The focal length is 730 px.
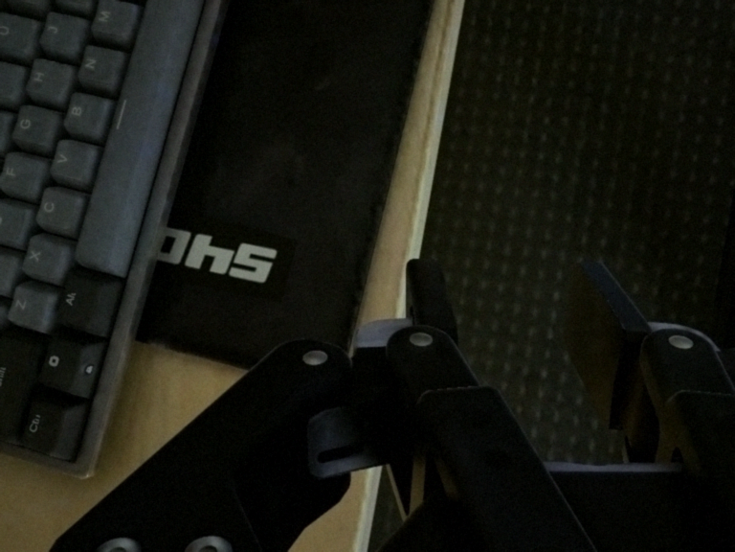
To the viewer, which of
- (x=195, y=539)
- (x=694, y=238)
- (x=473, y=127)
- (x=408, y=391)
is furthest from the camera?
(x=473, y=127)

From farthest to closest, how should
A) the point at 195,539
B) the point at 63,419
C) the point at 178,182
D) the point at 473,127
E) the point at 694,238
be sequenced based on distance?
the point at 473,127 > the point at 694,238 > the point at 178,182 > the point at 63,419 > the point at 195,539

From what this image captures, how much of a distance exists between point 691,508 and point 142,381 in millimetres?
244

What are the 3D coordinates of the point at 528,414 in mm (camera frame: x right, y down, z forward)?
(221, 189, 998)

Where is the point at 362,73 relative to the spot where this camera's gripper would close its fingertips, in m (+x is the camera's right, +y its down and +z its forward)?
(-0.034, -0.085, 0.116)

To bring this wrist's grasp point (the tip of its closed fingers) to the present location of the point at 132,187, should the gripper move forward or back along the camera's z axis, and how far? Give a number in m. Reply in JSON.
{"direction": "forward", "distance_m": 0.099}

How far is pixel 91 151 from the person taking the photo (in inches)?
10.81

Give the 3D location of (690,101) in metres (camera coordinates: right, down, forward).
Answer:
(0.443, -0.239, 1.001)

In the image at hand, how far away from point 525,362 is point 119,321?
79.9cm

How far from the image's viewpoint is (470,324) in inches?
40.38

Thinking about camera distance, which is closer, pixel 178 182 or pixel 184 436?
pixel 184 436

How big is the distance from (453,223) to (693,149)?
0.339 meters

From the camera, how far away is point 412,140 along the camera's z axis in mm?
285

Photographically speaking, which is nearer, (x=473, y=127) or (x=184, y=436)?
(x=184, y=436)

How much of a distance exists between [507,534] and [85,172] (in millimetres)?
240

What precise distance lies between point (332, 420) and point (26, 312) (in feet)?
0.645

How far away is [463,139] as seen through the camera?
1055 millimetres

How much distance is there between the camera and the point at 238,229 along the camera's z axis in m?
0.291

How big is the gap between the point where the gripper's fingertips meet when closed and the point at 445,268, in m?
0.871

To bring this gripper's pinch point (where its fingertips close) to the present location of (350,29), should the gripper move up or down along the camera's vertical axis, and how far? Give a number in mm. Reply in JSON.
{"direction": "up", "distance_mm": 103}

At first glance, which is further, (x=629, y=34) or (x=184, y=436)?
(x=629, y=34)

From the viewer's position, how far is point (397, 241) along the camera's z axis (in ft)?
0.924

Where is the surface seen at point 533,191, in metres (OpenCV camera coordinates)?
(0.234, -0.119, 1.028)

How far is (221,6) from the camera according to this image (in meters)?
0.286

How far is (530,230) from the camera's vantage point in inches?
40.29

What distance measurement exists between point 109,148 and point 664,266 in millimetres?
868

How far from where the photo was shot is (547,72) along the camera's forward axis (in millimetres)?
1042
